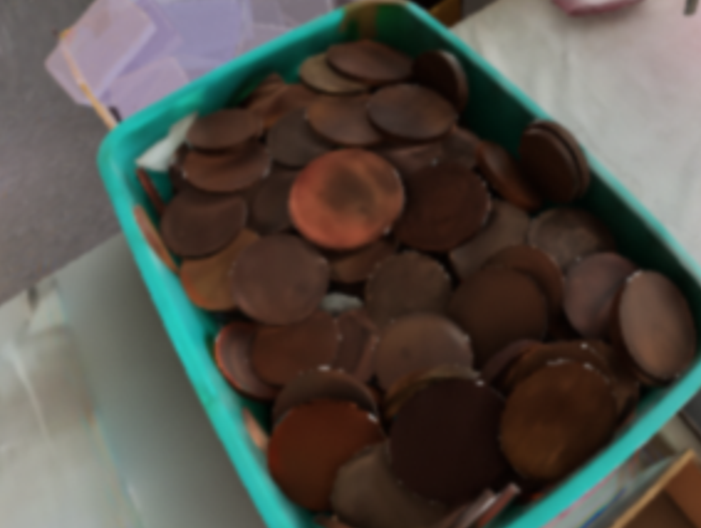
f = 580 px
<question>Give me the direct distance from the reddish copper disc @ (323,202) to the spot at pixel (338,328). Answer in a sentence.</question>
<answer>Taking depth into account, the reddish copper disc @ (323,202) and the spot at pixel (338,328) are 4.3 in apart.</answer>
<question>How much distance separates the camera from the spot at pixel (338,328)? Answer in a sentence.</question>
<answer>Seen from the camera, the spot at pixel (338,328) lies at a depth of 17.3 in.</answer>
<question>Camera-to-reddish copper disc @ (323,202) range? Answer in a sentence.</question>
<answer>Measured from the camera, the reddish copper disc @ (323,202) is 18.9 in away.</answer>
